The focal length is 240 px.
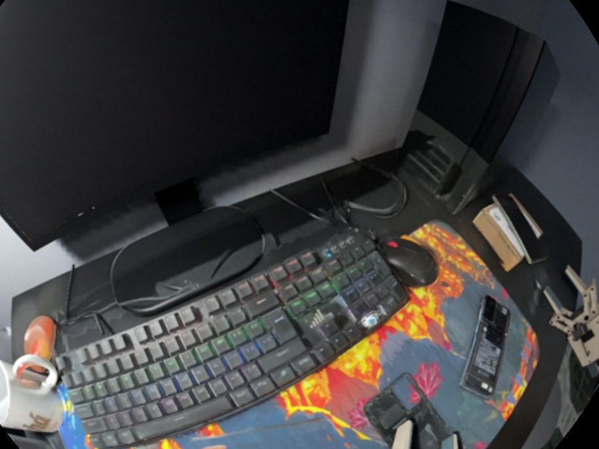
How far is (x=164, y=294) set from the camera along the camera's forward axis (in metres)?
0.266

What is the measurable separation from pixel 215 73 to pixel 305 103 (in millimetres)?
130

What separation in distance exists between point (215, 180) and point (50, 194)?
0.775 ft

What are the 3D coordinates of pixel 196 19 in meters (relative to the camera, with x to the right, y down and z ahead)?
(-0.088, -0.178, 0.145)

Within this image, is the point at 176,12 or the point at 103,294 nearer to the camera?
the point at 176,12

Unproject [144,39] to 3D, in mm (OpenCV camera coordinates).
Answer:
(-128, -154, 132)

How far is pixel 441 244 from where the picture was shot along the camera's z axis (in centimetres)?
36.9

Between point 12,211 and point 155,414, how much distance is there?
0.866 ft

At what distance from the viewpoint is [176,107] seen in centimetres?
19.9

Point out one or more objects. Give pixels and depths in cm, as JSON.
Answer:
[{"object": "black keyboard", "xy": [189, 371], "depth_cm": 19.8}, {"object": "black phone", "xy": [493, 341], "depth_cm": 25.5}, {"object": "black cable", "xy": [381, 215], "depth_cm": 39.2}, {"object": "computer case", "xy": [476, 84], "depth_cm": 27.6}, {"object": "cardboard box", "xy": [486, 222], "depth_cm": 37.3}]

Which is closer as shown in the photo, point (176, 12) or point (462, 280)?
point (176, 12)

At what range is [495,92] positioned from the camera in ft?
0.831

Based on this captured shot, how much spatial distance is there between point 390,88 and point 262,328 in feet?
1.504

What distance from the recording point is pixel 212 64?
0.619 feet

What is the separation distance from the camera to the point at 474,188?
360 millimetres

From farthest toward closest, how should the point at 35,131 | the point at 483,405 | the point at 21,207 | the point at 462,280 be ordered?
the point at 462,280, the point at 483,405, the point at 21,207, the point at 35,131

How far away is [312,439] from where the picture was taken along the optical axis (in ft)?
0.622

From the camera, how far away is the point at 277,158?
1.278 feet
